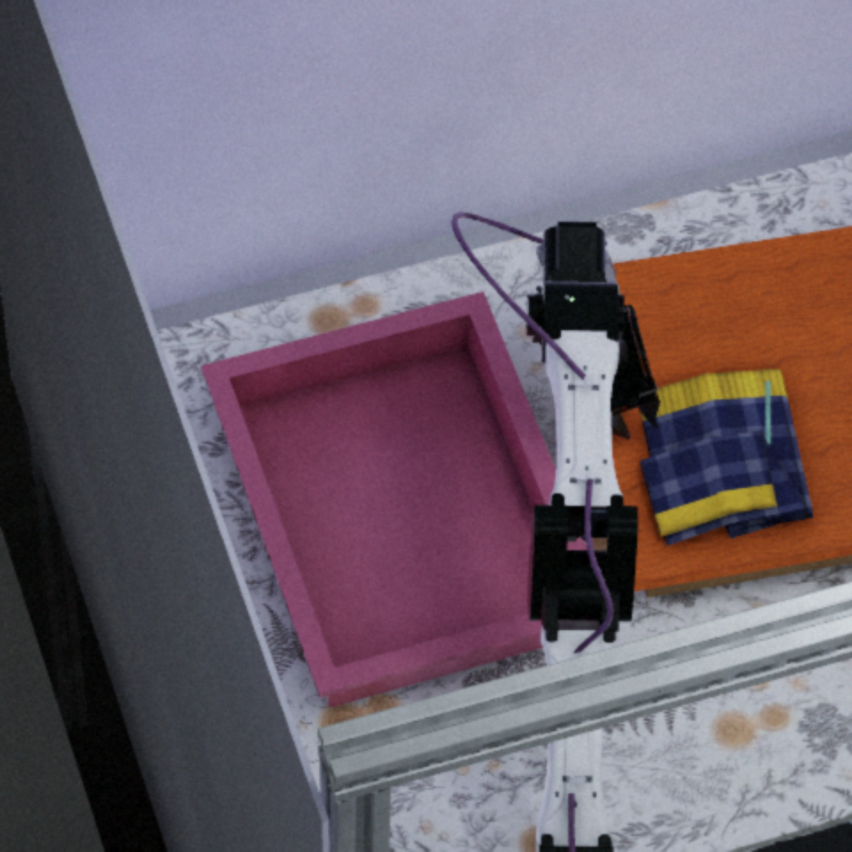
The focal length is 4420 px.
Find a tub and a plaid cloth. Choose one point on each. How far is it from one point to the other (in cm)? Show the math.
Tub: pixel (366, 522), depth ≈ 424.4 cm
Plaid cloth: pixel (691, 469), depth ≈ 418.4 cm
Difference in the image plane ≈ 31.4 cm
Depth difference = 424.4 - 418.4 = 6.0 cm
Straight-line distance = √(difference in the image plane² + depth difference²) = √(31.4² + 6.0²) = 32.0 cm
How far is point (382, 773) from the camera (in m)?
3.017
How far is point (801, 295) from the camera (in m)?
4.325
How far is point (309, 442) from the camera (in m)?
4.289
